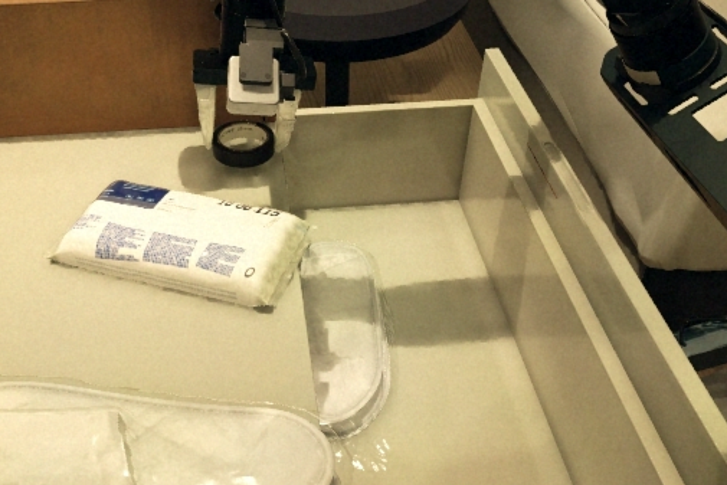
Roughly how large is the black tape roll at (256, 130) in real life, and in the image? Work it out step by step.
Real span: about 6.1 cm
Edges: (211, 144), (274, 144)
Span in pixels = 274 - 211 = 63 px
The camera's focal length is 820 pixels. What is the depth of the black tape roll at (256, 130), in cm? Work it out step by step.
Distance from the camera = focal length * real span / span in pixels = 820 * 6.1 / 63 = 79.4 cm
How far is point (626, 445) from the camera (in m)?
0.66
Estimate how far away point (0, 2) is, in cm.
77.5
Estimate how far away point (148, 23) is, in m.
0.79
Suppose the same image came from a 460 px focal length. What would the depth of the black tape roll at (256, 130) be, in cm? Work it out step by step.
Distance from the camera = focal length * real span / span in pixels = 460 * 6.1 / 63 = 44.5 cm
